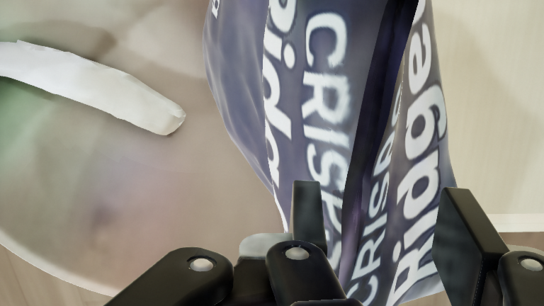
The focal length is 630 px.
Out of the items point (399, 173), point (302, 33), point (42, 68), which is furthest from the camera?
point (42, 68)

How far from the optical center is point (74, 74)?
421 mm

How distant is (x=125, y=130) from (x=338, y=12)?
0.32 m

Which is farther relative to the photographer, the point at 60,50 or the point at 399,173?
the point at 60,50

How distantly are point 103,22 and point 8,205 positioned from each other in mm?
137

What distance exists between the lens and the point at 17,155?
41.5cm

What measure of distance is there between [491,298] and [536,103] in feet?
1.24

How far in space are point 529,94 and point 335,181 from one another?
32.9 centimetres

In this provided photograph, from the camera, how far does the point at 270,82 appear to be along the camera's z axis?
21.8 cm

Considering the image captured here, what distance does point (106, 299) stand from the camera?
5.404ft

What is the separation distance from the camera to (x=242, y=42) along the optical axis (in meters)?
0.31

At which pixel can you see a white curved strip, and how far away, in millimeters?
(36, 59), 404 millimeters

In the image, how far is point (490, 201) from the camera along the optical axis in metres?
0.52

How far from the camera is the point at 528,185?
20.14 inches

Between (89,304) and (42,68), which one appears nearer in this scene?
(42,68)

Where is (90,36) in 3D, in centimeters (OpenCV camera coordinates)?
(-12.5, -8.0, 43.4)

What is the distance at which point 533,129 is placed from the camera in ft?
1.58

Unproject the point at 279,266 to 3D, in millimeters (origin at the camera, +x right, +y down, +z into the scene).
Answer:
(1, 21, 119)
